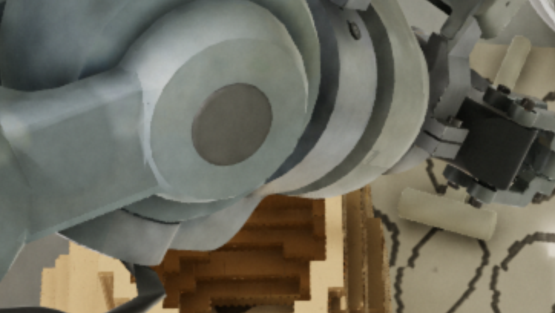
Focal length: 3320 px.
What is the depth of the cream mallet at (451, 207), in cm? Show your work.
Real span: about 4.3 cm
Edges: (401, 194), (496, 220)
Apparent span = sqrt((496 - 401)^2 + (220 - 194)^2) = 98 px
Depth = focal length * real span / apparent span = 3320 * 4.3 / 98 = 145.7 cm
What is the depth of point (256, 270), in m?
1.407
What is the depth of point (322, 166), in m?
1.064
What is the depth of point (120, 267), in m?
1.272
